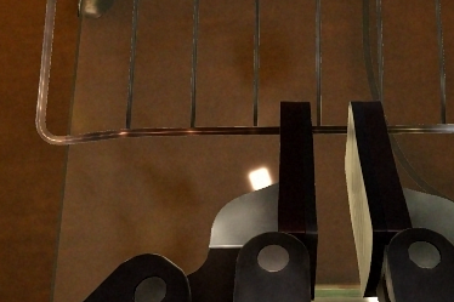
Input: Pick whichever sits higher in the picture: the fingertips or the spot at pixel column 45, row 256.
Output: the fingertips
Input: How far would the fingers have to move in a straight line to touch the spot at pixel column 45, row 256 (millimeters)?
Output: ~167 millimeters
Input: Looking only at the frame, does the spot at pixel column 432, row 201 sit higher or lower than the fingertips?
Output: lower
